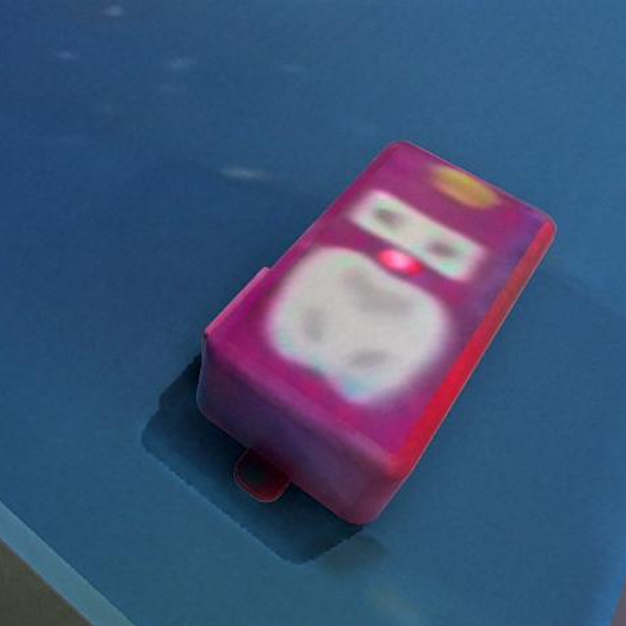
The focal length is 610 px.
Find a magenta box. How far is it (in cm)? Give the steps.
Position in the image: (405, 251)
Edge pixels: (250, 495), (452, 164)
Span in pixels = √((452 - 250)² + (495 - 164)²) = 388 px
True span ≈ 11.1 cm
Depth = focal length · true span / span in pixels = 610 · 11.1 / 388 = 17.5 cm
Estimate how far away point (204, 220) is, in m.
0.21
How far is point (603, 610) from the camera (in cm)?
14.9
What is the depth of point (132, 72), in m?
0.25
